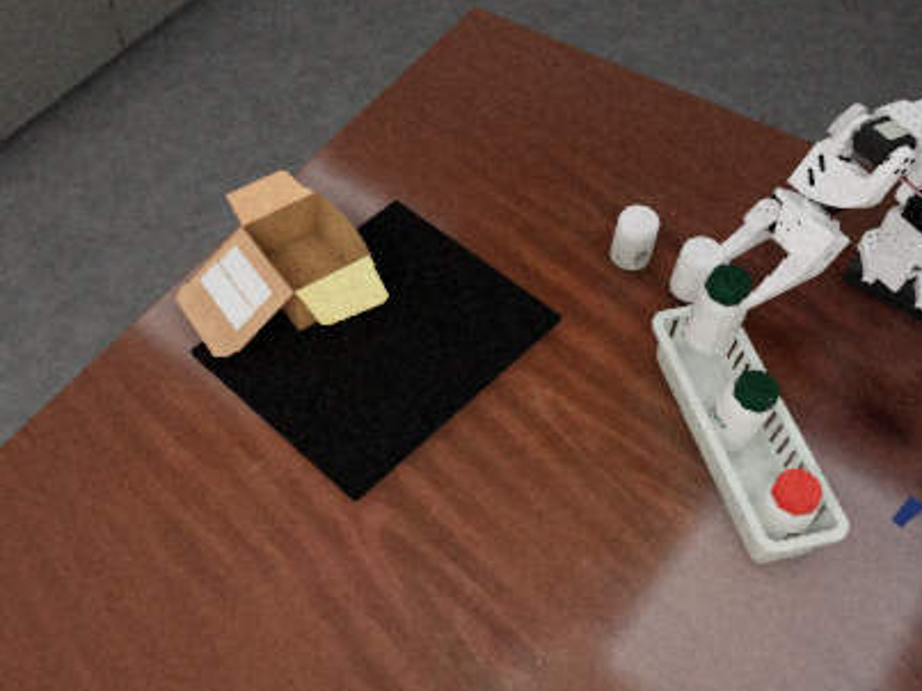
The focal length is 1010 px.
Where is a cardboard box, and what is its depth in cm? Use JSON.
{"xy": [271, 280], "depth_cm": 99.5}
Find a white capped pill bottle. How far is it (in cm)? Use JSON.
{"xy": [634, 218], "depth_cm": 103.9}
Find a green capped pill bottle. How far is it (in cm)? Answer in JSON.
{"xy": [701, 328], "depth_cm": 89.9}
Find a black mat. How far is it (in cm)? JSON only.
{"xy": [378, 358], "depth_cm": 100.5}
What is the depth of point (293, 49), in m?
2.558
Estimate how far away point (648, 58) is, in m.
2.516
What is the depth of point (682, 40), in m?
2.556
